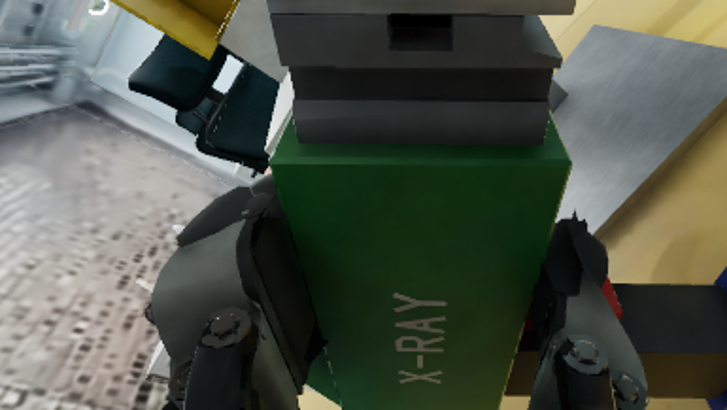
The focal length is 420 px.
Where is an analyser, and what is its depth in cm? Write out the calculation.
Pixel: (416, 163)
Opposite edges: (272, 173), (568, 178)
Size in the image = √((568 - 272)² + (178 - 173)²) = 296 px
True size ≈ 5.9 cm
Depth = focal length × true size / size in the image = 420 × 5.9 / 296 = 8.4 cm
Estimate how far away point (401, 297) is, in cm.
11.2
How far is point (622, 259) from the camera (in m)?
0.28
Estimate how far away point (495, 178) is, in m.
0.09
